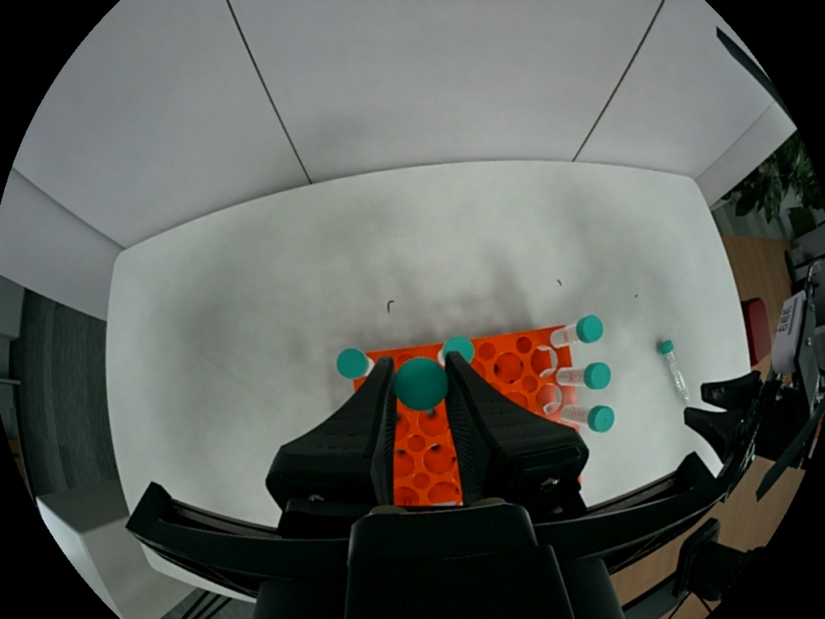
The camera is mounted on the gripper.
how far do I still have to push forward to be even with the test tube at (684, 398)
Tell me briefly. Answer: 9.4 cm.
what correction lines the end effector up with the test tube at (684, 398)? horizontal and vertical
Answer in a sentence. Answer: Shift 39.1 cm right and 15.6 cm down.
